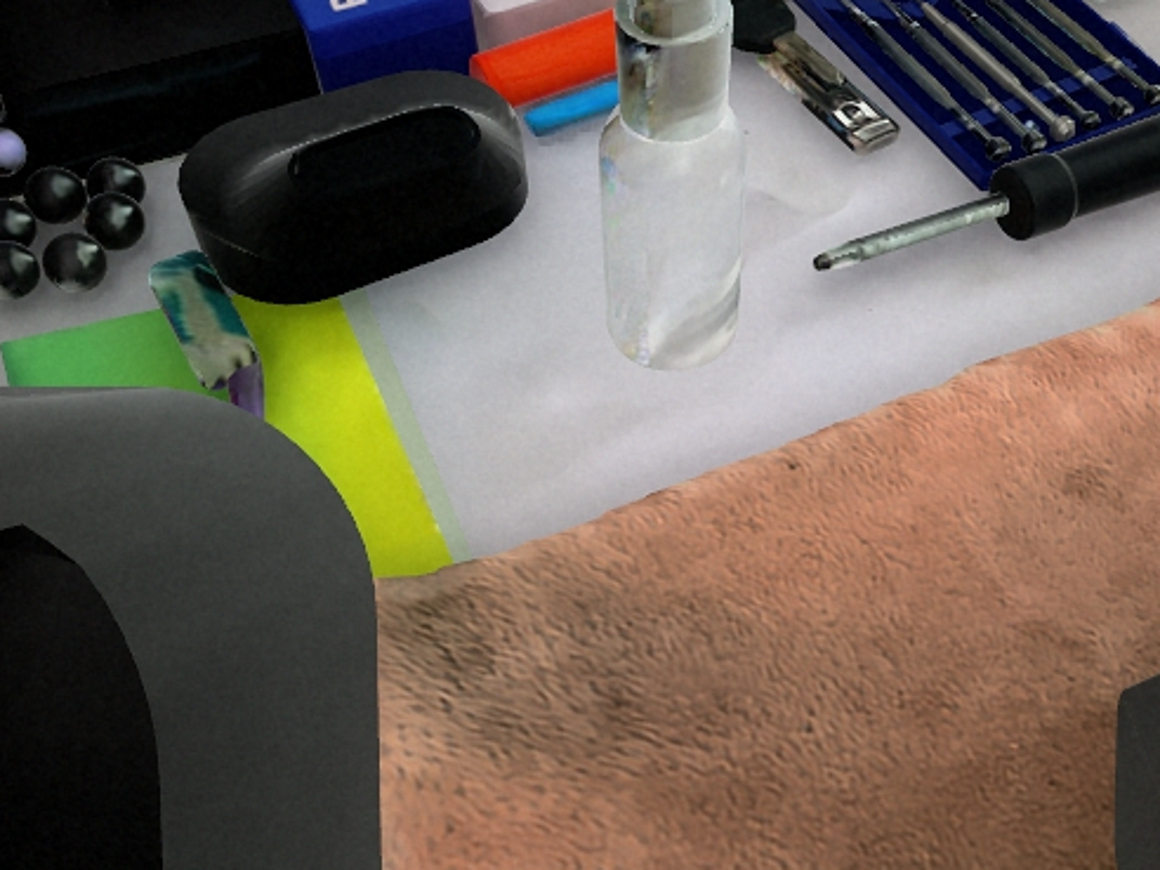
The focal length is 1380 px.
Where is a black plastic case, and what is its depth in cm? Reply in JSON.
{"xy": [387, 208], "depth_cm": 28.4}
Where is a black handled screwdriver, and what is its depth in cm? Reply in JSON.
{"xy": [1102, 185], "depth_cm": 33.0}
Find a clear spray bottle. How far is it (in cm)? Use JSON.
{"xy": [661, 211], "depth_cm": 26.9}
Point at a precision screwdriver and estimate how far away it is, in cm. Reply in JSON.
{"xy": [1029, 31], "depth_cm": 37.8}
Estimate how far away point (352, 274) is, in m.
0.315
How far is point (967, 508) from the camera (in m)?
0.280
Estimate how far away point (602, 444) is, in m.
0.296
